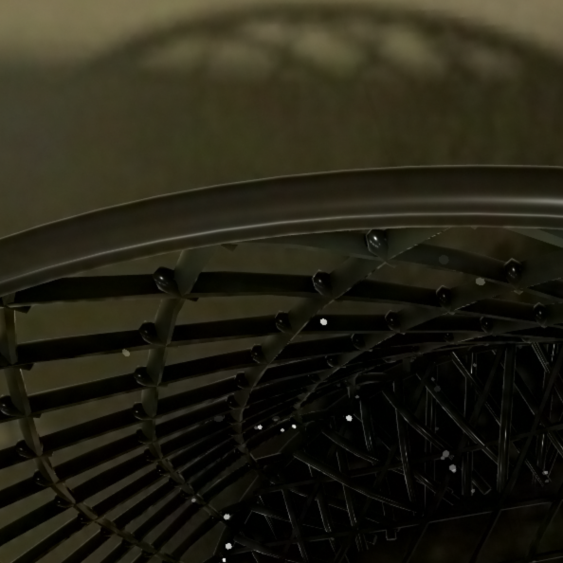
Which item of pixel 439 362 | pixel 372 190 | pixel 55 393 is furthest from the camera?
pixel 439 362

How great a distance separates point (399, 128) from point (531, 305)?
0.081 meters

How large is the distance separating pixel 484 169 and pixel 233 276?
0.022 meters

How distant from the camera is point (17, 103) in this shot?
0.180m

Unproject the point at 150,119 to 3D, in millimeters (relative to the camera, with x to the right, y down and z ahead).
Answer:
(-21, -26, 174)

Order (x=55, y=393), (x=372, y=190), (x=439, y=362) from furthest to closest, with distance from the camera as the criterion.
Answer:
1. (x=439, y=362)
2. (x=55, y=393)
3. (x=372, y=190)

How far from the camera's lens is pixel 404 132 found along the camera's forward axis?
16.3 cm

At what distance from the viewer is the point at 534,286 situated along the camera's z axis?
7.0 cm

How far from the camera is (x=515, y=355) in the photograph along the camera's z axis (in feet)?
0.519

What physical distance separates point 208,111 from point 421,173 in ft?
0.399

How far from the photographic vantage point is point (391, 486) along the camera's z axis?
16.8cm

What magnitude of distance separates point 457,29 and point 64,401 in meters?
0.099

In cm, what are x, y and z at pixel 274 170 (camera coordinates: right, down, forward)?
(-0.1, -1.8, 16.9)

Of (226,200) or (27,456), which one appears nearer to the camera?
(226,200)

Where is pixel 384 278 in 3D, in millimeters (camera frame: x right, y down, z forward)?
(16, -1, 166)

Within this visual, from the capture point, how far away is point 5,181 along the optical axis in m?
0.182

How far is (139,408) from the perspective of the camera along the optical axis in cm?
9.6

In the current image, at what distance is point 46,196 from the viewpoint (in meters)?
0.180

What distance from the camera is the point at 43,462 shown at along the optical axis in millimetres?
93

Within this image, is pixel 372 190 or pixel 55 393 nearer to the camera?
pixel 372 190

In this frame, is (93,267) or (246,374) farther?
(246,374)

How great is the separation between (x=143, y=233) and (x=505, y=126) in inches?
4.42
